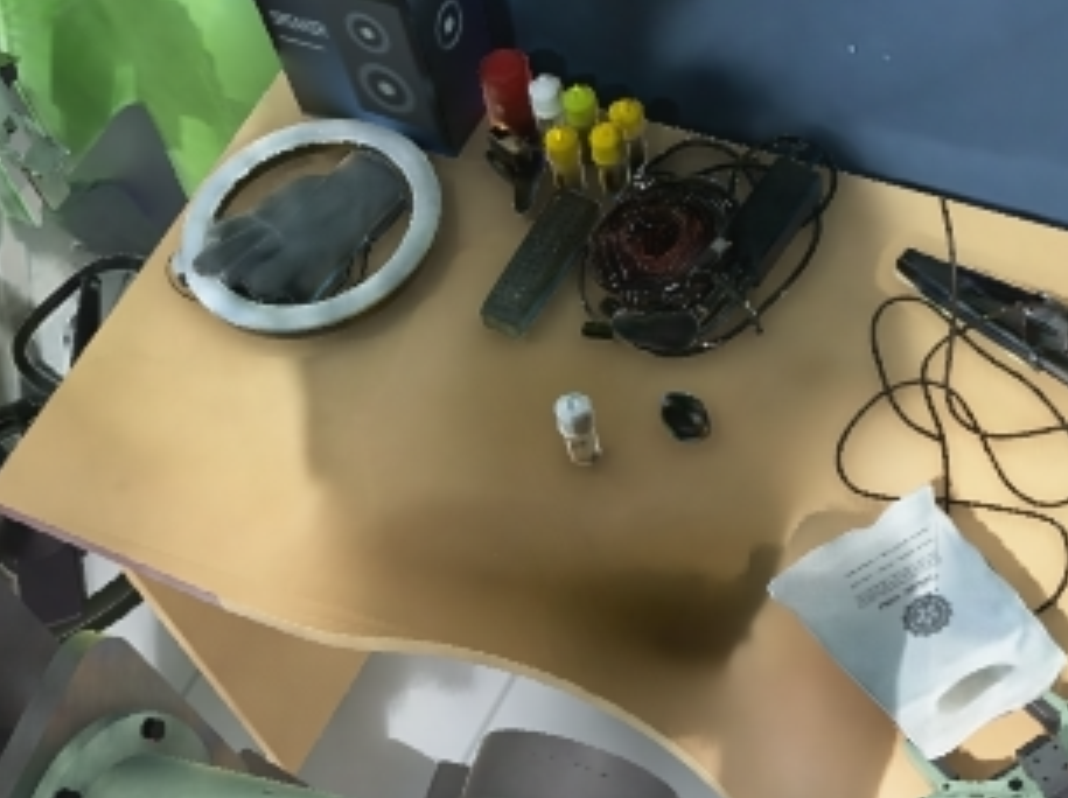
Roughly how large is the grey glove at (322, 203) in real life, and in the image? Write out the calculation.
Physical size ≈ 19.1 cm
Endpoints: (234, 291), (372, 154)
Size in pixels = sqrt((372 - 234)^2 + (291 - 154)^2) = 194 px
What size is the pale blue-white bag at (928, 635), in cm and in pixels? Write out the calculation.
Physical size ≈ 18.2 cm
Endpoints: (843, 533), (997, 718)
Size in pixels = sqrt((997 - 843)^2 + (718 - 533)^2) = 241 px
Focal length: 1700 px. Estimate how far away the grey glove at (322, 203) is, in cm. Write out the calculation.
Distance from the camera = focal length * physical size / size in pixels = 1700 * 19.1 / 194 = 167.4 cm
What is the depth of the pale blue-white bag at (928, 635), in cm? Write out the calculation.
Distance from the camera = focal length * physical size / size in pixels = 1700 * 18.2 / 241 = 128.4 cm
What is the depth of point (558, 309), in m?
1.522
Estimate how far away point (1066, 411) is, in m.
1.366
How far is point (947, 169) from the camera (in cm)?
155.6
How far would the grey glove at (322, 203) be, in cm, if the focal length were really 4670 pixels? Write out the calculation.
Distance from the camera = focal length * physical size / size in pixels = 4670 * 19.1 / 194 = 459.8 cm
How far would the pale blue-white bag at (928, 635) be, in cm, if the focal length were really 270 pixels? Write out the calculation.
Distance from the camera = focal length * physical size / size in pixels = 270 * 18.2 / 241 = 20.4 cm
